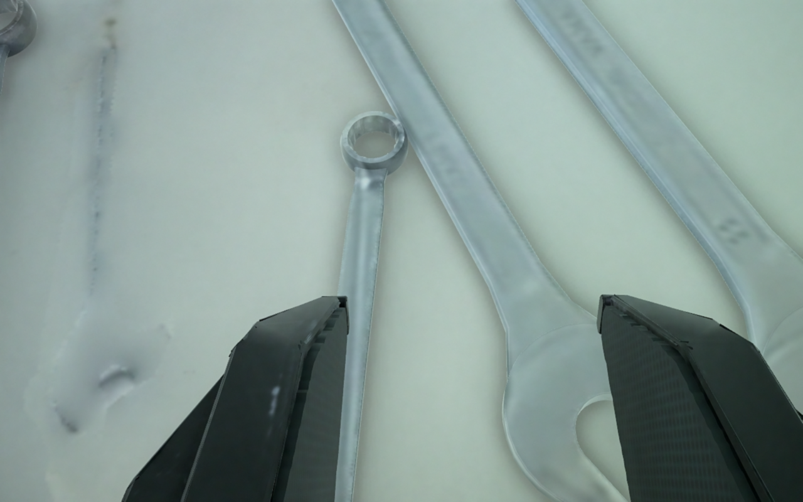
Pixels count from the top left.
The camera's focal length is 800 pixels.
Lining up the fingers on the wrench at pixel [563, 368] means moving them three centimetres to the right and five centimetres down.
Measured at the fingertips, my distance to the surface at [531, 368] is seven centimetres.
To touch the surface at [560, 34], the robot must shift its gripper three centimetres to the right, zero centimetres up and thirteen centimetres forward.
